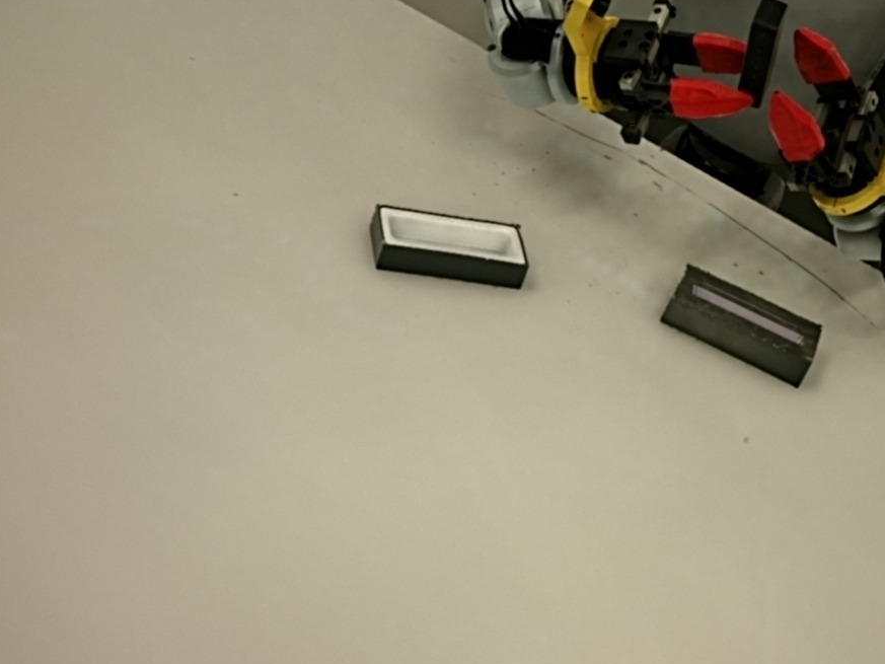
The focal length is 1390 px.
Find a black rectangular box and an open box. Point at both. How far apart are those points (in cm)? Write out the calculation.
Black rectangular box: at (781, 336), depth ≈ 101.3 cm
Open box: at (493, 265), depth ≈ 97.0 cm
Gap in the image plane ≈ 21.3 cm
Depth gap = 101.3 - 97.0 = 4.3 cm
Total distance = √(gap in the image plane² + depth gap²) = √(21.3² + 4.3²) = 21.7 cm
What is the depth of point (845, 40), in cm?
116.9
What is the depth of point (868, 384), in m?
1.050
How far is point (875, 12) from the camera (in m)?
1.147
